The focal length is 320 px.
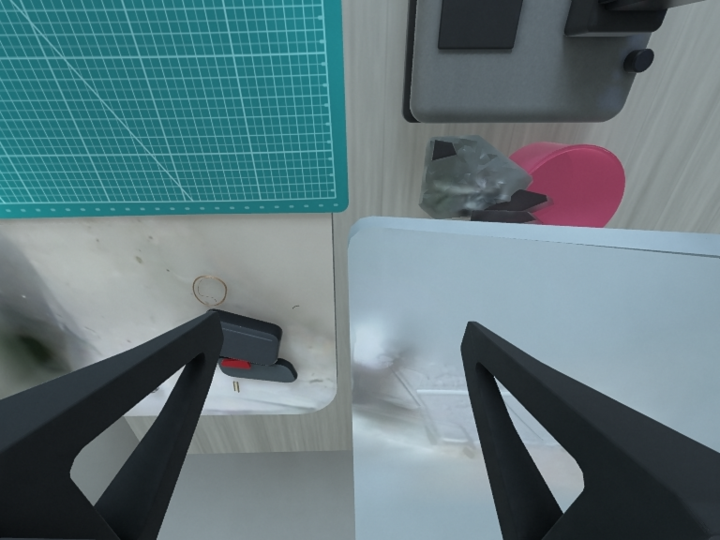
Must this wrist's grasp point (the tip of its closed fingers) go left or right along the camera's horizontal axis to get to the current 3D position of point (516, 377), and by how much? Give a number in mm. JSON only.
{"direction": "right", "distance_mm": 47}

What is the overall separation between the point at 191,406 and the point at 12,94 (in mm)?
217

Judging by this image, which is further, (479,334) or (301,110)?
(301,110)

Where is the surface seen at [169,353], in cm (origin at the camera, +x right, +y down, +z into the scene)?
(-5.0, 2.2, 8.5)

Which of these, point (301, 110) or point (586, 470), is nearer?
point (586, 470)

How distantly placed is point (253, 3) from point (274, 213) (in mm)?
112

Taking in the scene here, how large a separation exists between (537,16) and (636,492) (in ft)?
2.669

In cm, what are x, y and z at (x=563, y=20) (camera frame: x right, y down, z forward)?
(38.9, -47.7, 61.1)

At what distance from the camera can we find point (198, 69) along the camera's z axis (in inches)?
6.94

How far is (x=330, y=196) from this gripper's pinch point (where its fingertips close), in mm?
121

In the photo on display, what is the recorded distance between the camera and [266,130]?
0.193m

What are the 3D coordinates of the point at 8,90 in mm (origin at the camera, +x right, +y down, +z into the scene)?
(-197, -100, 179)

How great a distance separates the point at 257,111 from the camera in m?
0.187

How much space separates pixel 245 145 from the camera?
0.647 feet

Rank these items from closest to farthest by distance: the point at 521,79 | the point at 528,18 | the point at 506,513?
the point at 506,513, the point at 528,18, the point at 521,79

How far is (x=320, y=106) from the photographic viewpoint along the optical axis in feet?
0.613

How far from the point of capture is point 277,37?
170 millimetres

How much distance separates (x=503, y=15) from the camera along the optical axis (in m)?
0.600

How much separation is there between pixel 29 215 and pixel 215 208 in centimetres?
12.6

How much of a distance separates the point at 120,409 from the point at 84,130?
0.659 ft

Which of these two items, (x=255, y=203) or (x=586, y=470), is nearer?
(x=586, y=470)

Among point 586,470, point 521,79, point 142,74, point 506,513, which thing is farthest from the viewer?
point 521,79

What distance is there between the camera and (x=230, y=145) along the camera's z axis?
19.7 centimetres

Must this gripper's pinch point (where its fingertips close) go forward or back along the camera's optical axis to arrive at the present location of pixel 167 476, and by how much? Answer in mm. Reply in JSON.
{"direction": "back", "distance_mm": 31}

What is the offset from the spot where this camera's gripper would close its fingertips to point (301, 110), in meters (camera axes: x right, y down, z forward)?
(-0.028, -0.116, 0.069)

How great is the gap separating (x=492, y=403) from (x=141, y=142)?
0.232 meters

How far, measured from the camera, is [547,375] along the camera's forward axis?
0.077 meters
